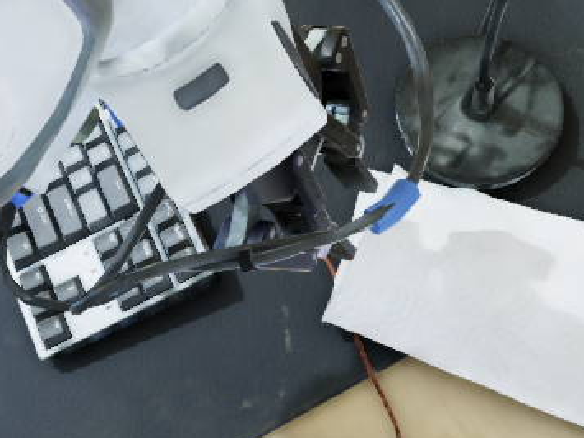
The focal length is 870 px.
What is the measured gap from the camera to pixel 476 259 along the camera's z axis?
579mm

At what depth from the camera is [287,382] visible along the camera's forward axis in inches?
23.45

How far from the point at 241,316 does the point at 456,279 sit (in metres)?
0.153

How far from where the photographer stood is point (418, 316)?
1.872ft

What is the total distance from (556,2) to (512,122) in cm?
12.1

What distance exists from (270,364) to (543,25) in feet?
1.094

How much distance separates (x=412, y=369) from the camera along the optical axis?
1.955ft

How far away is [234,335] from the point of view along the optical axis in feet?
2.001

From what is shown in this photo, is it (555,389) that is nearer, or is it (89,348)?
(555,389)

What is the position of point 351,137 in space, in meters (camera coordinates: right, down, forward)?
(0.032, -0.045, 0.477)

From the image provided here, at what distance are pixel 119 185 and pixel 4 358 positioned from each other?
0.474 ft

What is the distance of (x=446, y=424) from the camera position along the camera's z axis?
58.2cm

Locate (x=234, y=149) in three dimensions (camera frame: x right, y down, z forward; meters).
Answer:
(-0.020, -0.025, 0.308)

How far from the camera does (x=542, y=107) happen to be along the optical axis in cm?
62.7

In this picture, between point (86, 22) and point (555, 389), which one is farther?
point (555, 389)

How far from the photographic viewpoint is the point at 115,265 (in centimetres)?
35.7

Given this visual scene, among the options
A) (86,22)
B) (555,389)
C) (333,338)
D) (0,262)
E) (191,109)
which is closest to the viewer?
(86,22)
